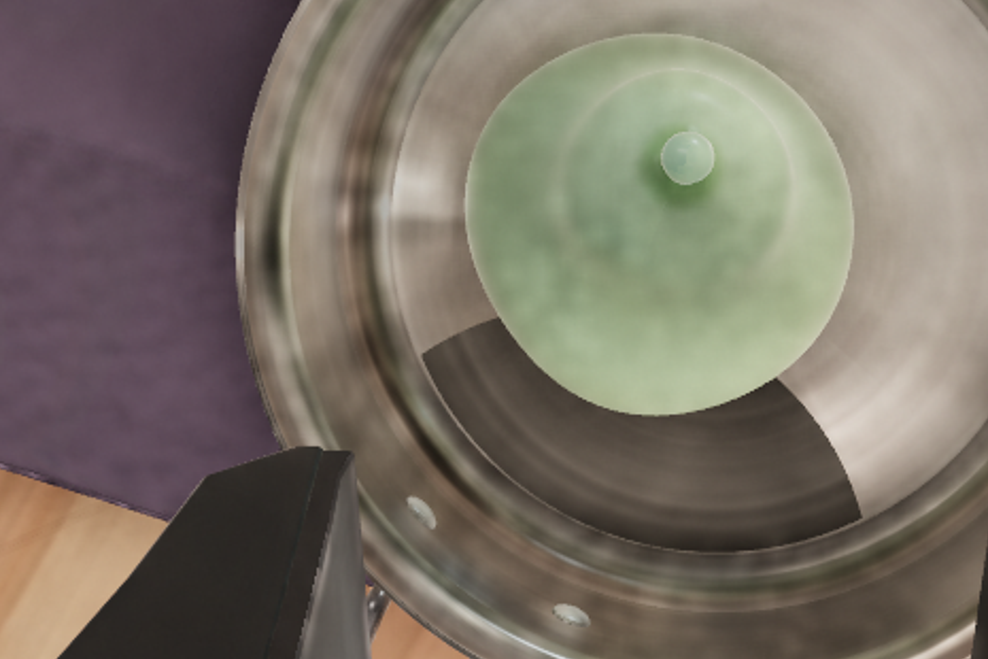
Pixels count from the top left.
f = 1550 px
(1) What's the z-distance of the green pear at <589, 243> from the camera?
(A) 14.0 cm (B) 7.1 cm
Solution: (A) 14.0 cm
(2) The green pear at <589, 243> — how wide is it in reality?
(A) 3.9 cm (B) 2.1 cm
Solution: (A) 3.9 cm
